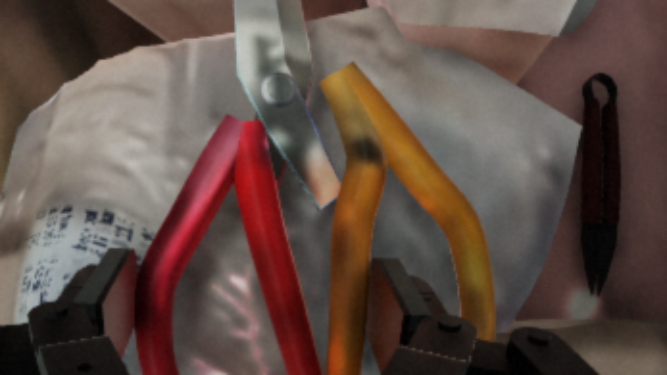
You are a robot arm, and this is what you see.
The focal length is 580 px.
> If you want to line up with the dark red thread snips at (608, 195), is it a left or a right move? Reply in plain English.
Relative to my fingers, the dark red thread snips at (608, 195) are on my right.
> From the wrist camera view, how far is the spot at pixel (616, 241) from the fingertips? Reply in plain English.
From the fingertips, the distance to the spot at pixel (616, 241) comes to 7.1 inches.
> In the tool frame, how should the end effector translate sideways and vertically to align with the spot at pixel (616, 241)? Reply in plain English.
In the gripper frame, pointing the fingers straight at the spot at pixel (616, 241) calls for a shift of 6.5 inches to the right and 0.5 inches down.
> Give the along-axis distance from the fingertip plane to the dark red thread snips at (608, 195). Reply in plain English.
Depth-wise, along the approach, the dark red thread snips at (608, 195) lie in front of the fingers by 3.0 inches.
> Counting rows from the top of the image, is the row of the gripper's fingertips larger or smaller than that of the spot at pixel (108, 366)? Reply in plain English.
The row number is smaller for the gripper's fingertips.
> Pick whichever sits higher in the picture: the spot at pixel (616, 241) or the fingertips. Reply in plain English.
In the picture, the spot at pixel (616, 241) appears higher than the fingertips.
